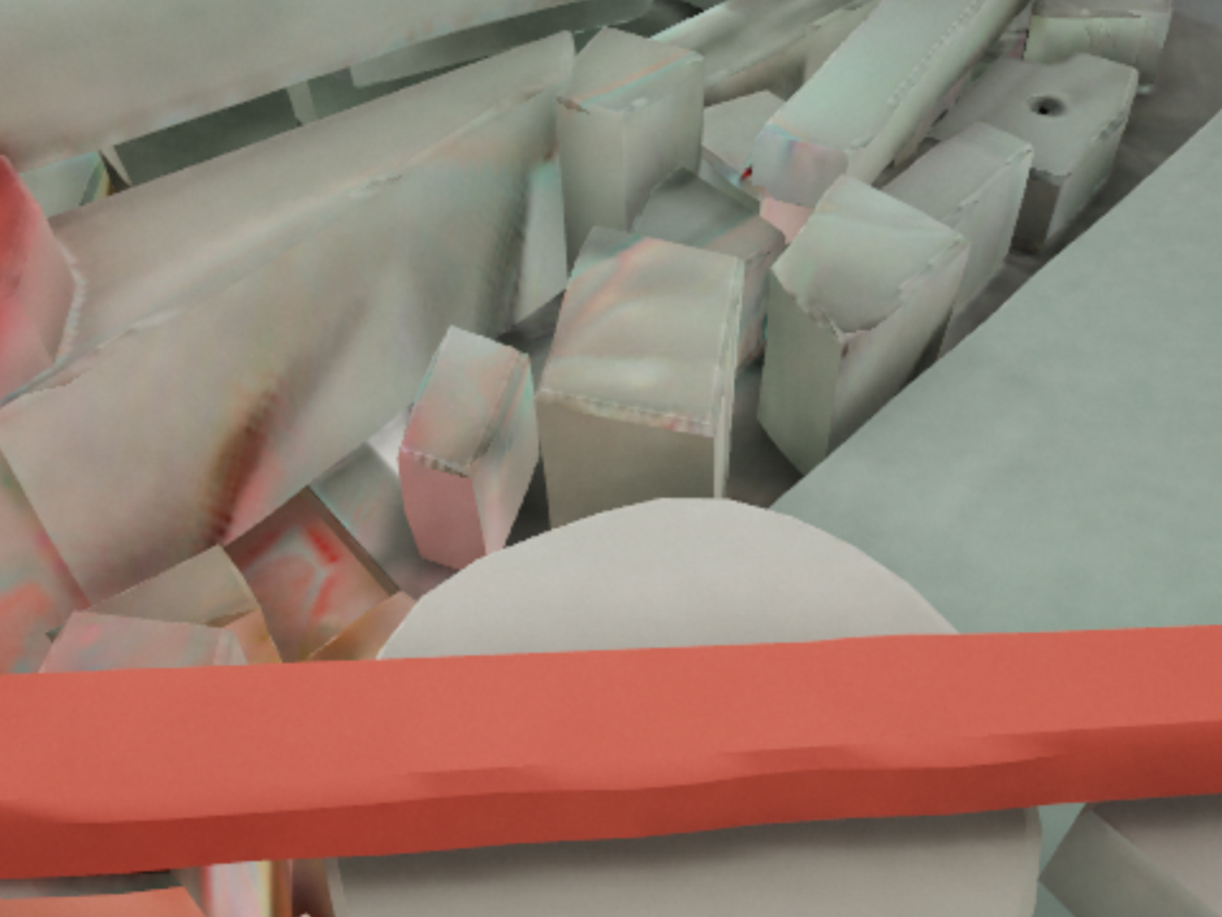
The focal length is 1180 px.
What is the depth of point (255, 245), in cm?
17.0
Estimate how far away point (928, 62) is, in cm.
23.0
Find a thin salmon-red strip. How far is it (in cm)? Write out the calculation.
Location: (478, 758)
Endpoints: (625, 650), (633, 837)
Apparent span = sqrt((633 - 625)^2 + (837 - 650)^2) = 187 px
Real span ≈ 1.9 cm
Depth = focal length * real span / apparent span = 1180 * 1.9 / 187 = 12.0 cm
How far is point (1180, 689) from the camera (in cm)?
11.4
